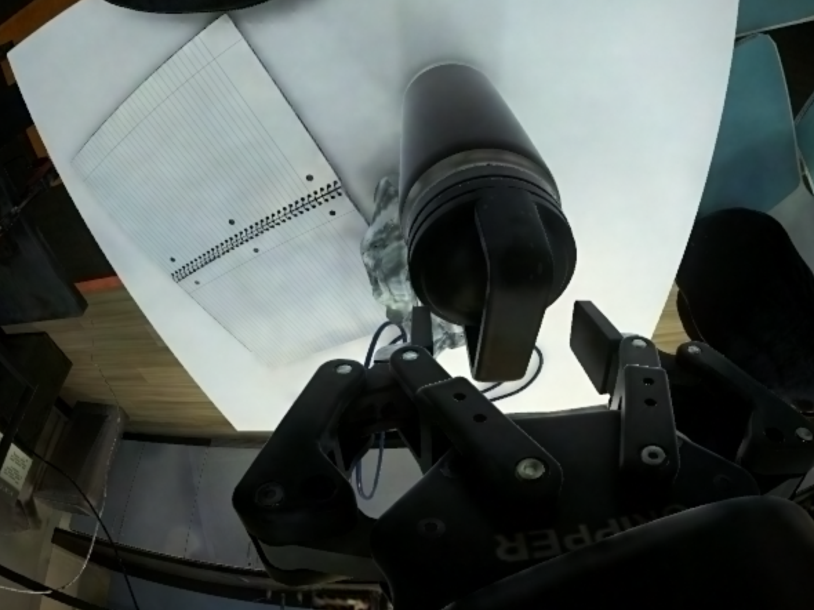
jaw tips to the surface at (207, 25) forward along the approach axis (centimeters) = 20.2
jaw tips to the dark water bottle near (443, 129) forward along the approach axis (centimeters) = 7.1
jaw tips to the spiral notebook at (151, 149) forward along the approach axis (centimeters) = 23.6
jaw tips to the surface at (251, 156) forward along the approach axis (centimeters) = 24.7
jaw tips to the surface at (242, 21) forward along the approach axis (centimeters) = 20.4
wrist-cam vertical offset from the gripper axis to the spiral notebook (centimeters; positive means up) = +8.1
the spiral notebook horizontal offset from tool tip (centimeters; count right as positive) = -30.7
offset from gripper axis to the dark water bottle near (443, 129) (centimeters; use signs: + is right and up) = [-2.0, +7.5]
